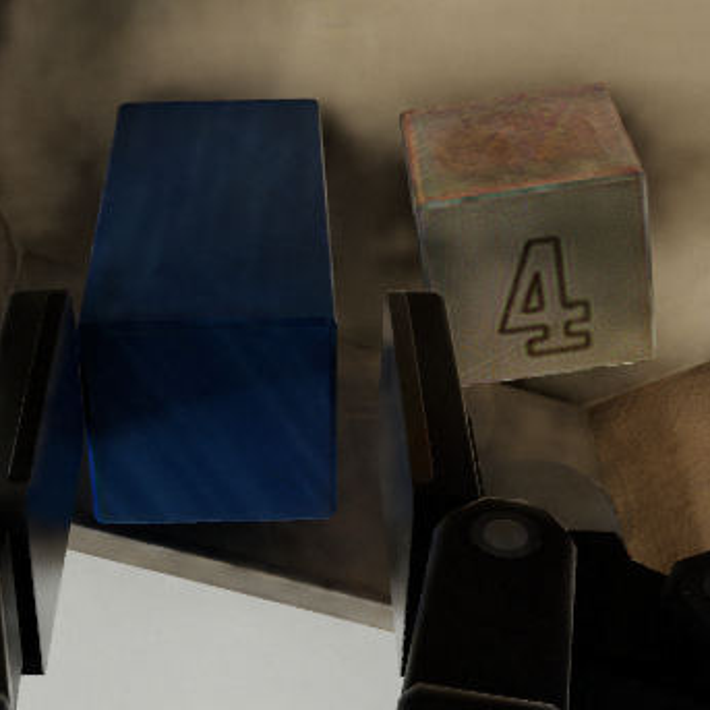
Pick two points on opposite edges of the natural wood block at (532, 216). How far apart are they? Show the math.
True size: about 3.9 cm
Opposite edges: (515, 95), (555, 374)
Size in pixels = sqrt((555 - 515)^2 + (374 - 95)^2) = 282 px
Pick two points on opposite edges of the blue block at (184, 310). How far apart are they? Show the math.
True size: about 2.8 cm
Opposite edges: (78, 313), (335, 308)
Size in pixels = sqrt((335 - 78)^2 + (313 - 308)^2) = 257 px
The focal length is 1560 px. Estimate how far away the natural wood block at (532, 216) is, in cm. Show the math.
Distance from the camera = focal length * true size / size in pixels = 1560 * 3.9 / 282 = 21.6 cm
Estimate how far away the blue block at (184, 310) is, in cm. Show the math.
Distance from the camera = focal length * true size / size in pixels = 1560 * 2.8 / 257 = 17.0 cm
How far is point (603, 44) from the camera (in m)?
0.216
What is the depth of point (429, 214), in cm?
19.7
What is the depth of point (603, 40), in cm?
21.6
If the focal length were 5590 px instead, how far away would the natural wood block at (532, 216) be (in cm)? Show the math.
Distance from the camera = focal length * true size / size in pixels = 5590 * 3.9 / 282 = 77.3 cm
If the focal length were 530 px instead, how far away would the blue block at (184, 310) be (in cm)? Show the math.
Distance from the camera = focal length * true size / size in pixels = 530 * 2.8 / 257 = 5.8 cm
